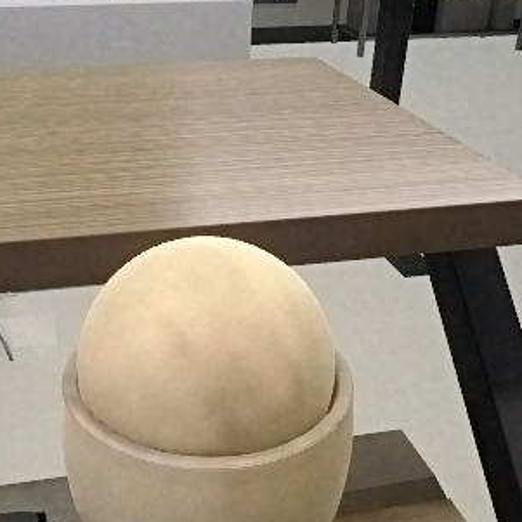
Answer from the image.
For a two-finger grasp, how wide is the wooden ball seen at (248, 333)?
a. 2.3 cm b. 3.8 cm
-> b
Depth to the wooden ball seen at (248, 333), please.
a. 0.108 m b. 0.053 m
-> a
